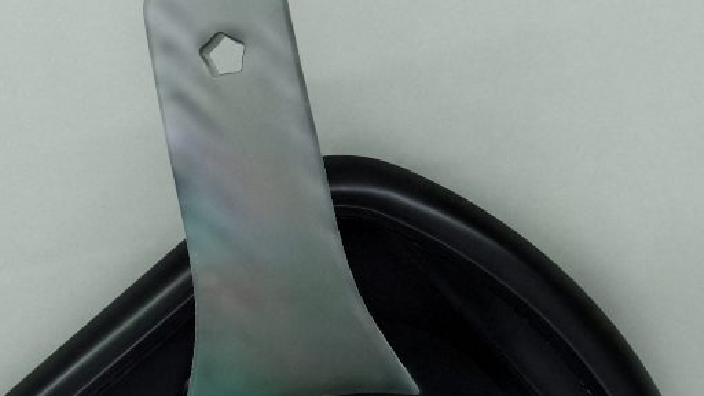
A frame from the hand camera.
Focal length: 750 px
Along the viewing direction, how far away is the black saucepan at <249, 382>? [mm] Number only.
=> 121
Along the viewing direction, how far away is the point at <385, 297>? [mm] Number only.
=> 198
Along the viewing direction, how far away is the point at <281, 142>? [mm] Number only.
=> 120
